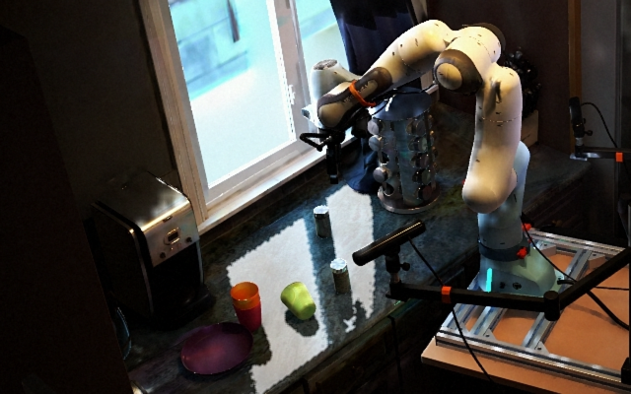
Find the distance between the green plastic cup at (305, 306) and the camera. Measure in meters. 3.15 m
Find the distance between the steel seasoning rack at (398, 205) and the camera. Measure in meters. 3.52 m
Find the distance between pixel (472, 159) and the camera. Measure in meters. 2.90 m
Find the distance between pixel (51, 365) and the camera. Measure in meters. 2.09 m
